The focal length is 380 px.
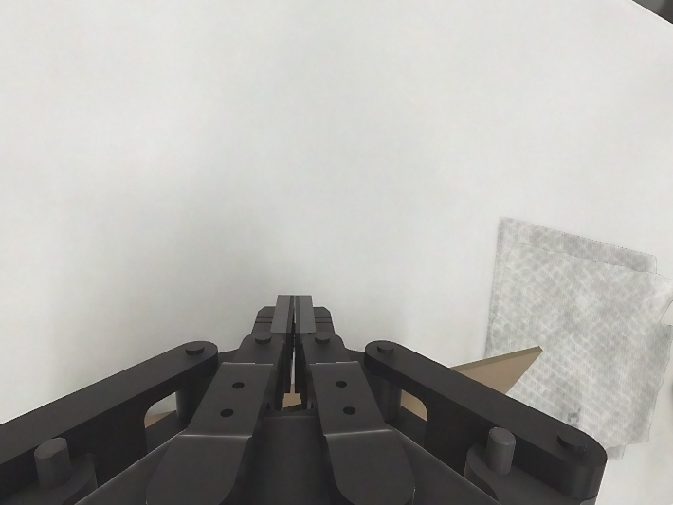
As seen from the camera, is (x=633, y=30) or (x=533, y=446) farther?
(x=633, y=30)

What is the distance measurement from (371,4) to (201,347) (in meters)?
0.275

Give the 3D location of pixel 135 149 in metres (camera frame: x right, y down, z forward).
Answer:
(-0.117, -0.060, 0.219)

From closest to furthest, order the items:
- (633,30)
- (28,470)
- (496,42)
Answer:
(28,470) < (496,42) < (633,30)

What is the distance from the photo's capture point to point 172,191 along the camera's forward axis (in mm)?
229

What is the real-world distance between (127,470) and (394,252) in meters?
0.250

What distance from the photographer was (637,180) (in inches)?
16.62

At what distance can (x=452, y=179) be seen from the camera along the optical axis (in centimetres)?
31.6

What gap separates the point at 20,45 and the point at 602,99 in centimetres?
47.7

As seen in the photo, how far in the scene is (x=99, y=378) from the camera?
22.0 centimetres

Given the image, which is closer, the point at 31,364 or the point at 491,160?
the point at 31,364

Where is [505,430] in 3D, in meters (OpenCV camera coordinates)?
(0.035, 0.037, 0.078)

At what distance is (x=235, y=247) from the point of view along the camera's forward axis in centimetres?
24.7

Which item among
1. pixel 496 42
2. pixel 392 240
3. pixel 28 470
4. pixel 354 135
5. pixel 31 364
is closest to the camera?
pixel 28 470

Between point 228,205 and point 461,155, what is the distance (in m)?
0.196

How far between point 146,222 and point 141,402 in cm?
16.4

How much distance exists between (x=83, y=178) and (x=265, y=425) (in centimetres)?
19.9

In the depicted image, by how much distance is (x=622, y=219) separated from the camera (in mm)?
416

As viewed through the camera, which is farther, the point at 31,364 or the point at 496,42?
the point at 496,42

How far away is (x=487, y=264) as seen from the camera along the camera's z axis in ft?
1.115

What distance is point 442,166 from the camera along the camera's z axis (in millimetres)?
311

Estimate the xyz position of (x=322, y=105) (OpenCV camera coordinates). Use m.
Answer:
(-0.010, -0.103, 0.265)

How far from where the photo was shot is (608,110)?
0.392m
